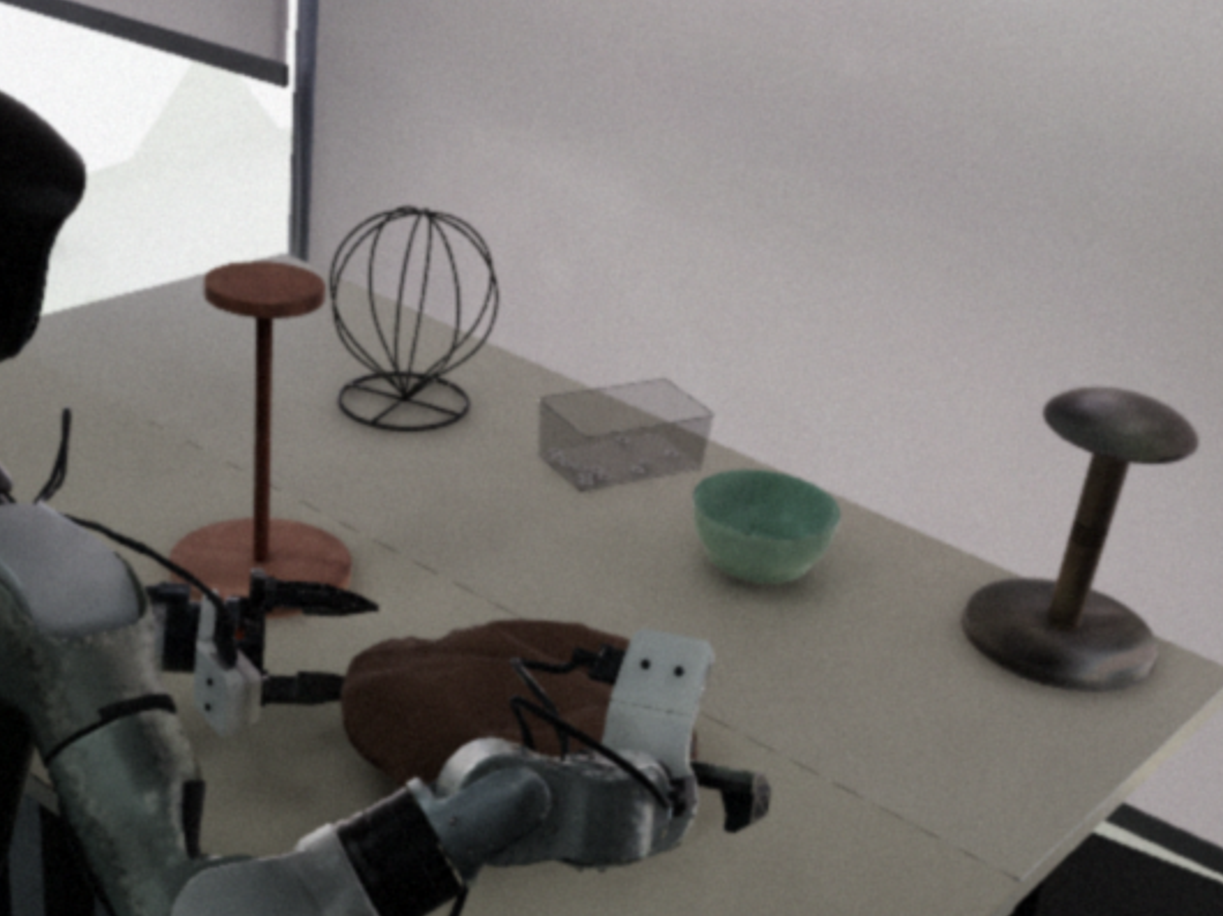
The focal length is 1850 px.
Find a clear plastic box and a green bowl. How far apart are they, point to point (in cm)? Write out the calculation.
Clear plastic box: at (601, 455), depth ~ 170.5 cm
Green bowl: at (767, 520), depth ~ 167.1 cm
Gap across the image ~ 16.4 cm
Depth gap = 170.5 - 167.1 = 3.4 cm
Straight-line distance = sqrt(gap across the image**2 + depth gap**2) = sqrt(16.4**2 + 3.4**2) = 16.7 cm
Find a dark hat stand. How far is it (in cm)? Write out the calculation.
Location: (1090, 628)
Edges: (1049, 684), (1107, 387)
Size in the image = sqrt((1107 - 1049)**2 + (684 - 387)**2) = 303 px
Actual size ~ 24.8 cm
Depth = focal length * actual size / size in the image = 1850 * 24.8 / 303 = 151.4 cm
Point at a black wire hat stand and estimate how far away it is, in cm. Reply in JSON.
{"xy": [418, 384], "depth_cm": 180.4}
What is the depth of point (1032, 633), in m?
1.563
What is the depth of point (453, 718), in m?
1.226
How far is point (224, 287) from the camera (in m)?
1.373
